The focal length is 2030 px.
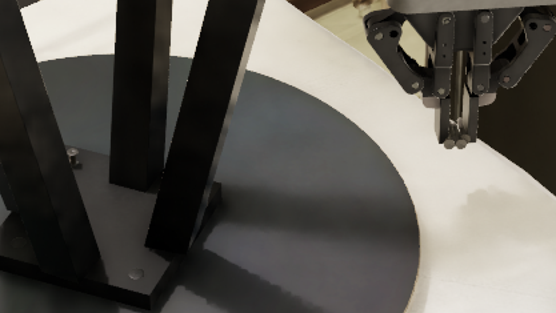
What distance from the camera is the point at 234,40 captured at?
122.8cm

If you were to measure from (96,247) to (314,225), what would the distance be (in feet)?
0.511

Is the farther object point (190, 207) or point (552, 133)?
point (552, 133)

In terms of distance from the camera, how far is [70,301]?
1.340 metres

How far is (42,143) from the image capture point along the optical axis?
48.30 inches

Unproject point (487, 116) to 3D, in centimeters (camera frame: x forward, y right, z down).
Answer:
(199.4, 20.6, -3.9)

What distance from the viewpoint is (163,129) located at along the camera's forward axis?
1410mm

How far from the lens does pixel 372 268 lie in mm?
1364

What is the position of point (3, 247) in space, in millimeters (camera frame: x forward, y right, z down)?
(1362, -185, 61)

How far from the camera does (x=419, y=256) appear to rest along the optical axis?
4.505ft

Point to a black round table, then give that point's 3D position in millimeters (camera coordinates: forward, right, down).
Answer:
(111,276), at (1338, -110, 79)

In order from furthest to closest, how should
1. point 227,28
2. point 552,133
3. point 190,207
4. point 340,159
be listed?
point 552,133
point 340,159
point 190,207
point 227,28

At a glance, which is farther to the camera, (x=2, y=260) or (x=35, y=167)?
(x=2, y=260)

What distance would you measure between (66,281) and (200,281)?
89mm

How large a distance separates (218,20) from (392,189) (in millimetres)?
259

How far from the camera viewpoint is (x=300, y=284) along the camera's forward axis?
53.23 inches

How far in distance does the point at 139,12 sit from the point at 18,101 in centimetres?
19.4

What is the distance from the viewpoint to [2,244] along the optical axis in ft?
4.474
